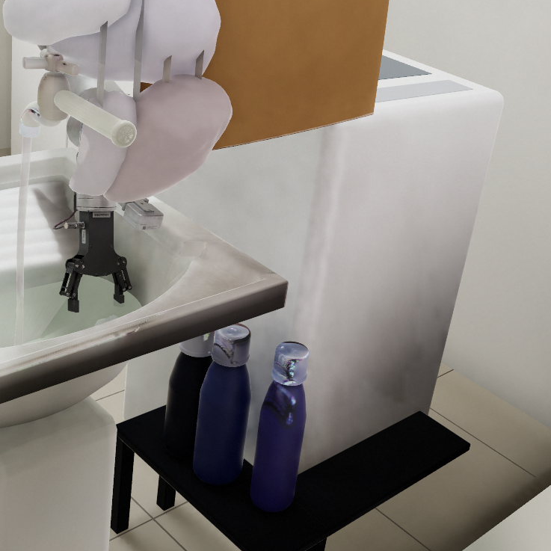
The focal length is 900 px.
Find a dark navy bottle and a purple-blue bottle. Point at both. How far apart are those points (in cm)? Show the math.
Dark navy bottle: pixel (216, 413), depth ~ 164.2 cm
Purple-blue bottle: pixel (284, 416), depth ~ 158.3 cm
Difference across the image ~ 12.8 cm
Depth difference = 164.2 - 158.3 = 5.9 cm
Total distance = sqrt(difference across the image**2 + depth difference**2) = sqrt(12.8**2 + 5.9**2) = 14.1 cm
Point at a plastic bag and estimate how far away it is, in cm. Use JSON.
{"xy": [114, 106], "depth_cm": 103.6}
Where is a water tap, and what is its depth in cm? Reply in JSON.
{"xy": [47, 105], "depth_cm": 103.0}
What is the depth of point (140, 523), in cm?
196.9
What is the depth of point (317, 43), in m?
1.265
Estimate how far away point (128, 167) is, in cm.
108.7
